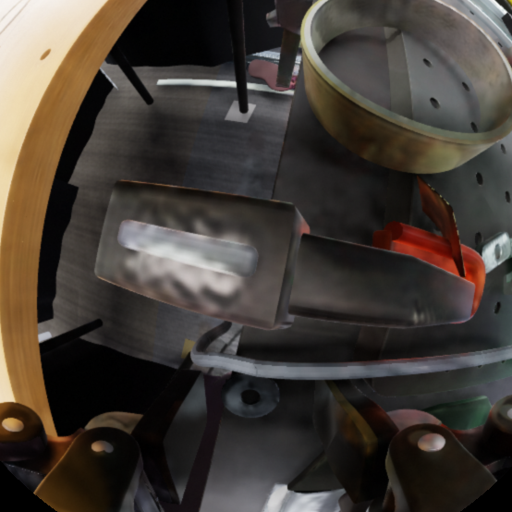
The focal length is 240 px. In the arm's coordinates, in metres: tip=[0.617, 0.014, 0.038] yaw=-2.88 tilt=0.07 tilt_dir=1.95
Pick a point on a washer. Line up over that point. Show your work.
Washer: at (264, 401)
Going straight down, the gripper lands at: (259, 382)
Gap right in the picture ≈ 0.003 m
Gap up in the picture ≈ -0.009 m
Picture right, in the arm's axes = (cos(yaw), sin(yaw)) = (cos(-2.88), sin(-2.88)) = (-0.966, -0.259)
Picture up, in the arm's axes = (-sin(yaw), cos(yaw)) = (0.259, -0.966)
Move = gap right × picture right + gap up × picture up = 0.003 × (-0.966, -0.259) + (-0.009) × (0.259, -0.966) = (-0.005, 0.008) m
Goal = tip + move = (0.617, 0.014) + (-0.005, 0.008) = (0.612, 0.022) m
Distance to move = √((-0.005)² + 0.008²) = 0.009 m
Lined up already (within 0.02 m)? 0.009 < 0.02, so yes
